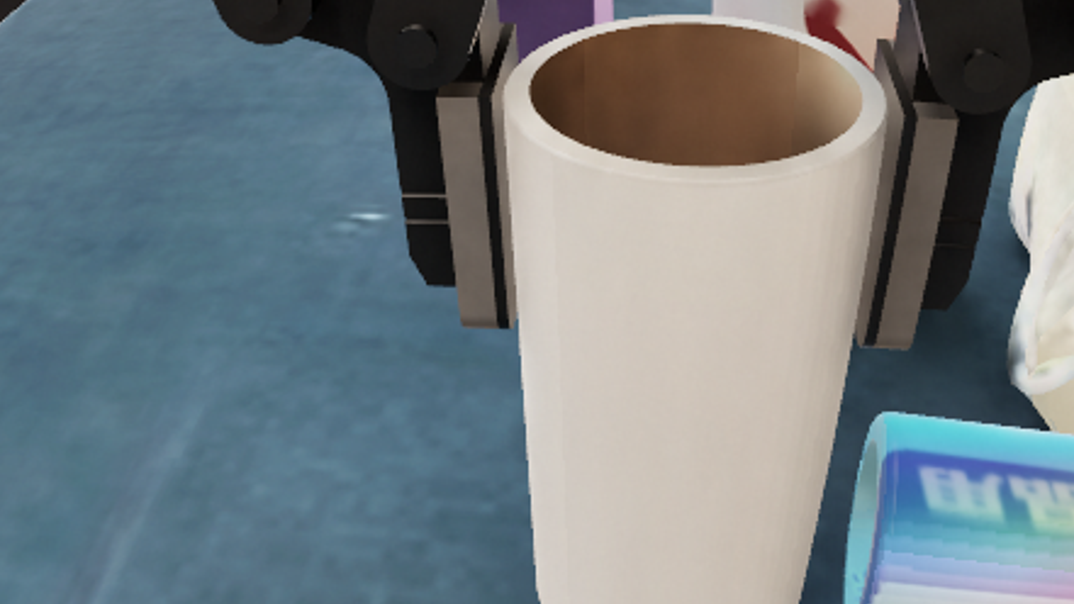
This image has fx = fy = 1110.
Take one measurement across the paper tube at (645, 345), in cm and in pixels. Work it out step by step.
Real size ≈ 4.4 cm
Endpoints: (521, 345), (851, 345)
Size in pixels = 851 - 521 = 330 px
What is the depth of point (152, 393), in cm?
26.4
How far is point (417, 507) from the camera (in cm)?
23.2
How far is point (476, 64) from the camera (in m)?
0.129
